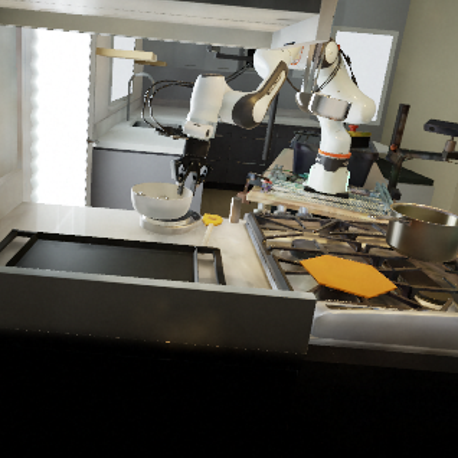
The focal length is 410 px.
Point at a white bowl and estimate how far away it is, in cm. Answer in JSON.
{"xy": [169, 210], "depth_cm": 111.3}
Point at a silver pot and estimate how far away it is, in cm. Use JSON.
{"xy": [416, 226], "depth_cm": 98.5}
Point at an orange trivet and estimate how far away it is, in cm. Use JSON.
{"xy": [340, 280], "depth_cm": 85.5}
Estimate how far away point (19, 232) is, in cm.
100.8
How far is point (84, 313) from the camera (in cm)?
68.4
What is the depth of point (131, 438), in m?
0.751
